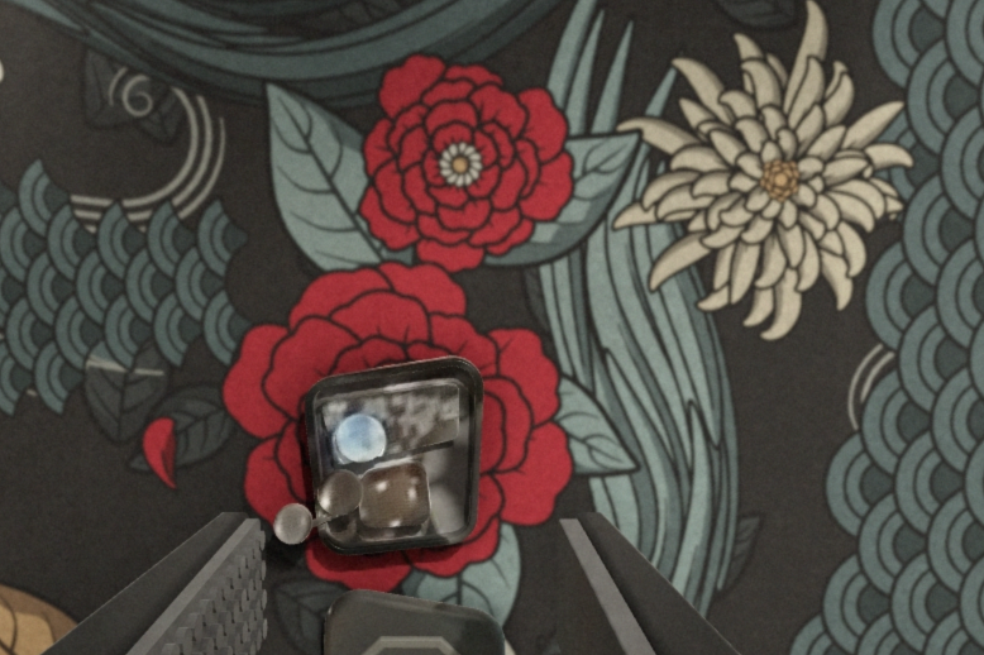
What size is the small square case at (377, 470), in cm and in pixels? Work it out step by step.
Real span ≈ 3.8 cm
Edges: (374, 552), (383, 367)
Span in pixels = √((383 - 374)² + (552 - 367)²) = 185 px
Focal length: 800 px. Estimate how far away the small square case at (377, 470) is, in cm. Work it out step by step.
Distance = focal length · real span / span in pixels = 800 · 3.8 / 185 = 16.4 cm
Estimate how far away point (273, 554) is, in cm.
16.8
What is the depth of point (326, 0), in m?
0.156
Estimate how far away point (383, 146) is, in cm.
15.9
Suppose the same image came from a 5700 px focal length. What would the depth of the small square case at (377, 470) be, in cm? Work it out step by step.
Distance = focal length · real span / span in pixels = 5700 · 3.8 / 185 = 117.1 cm
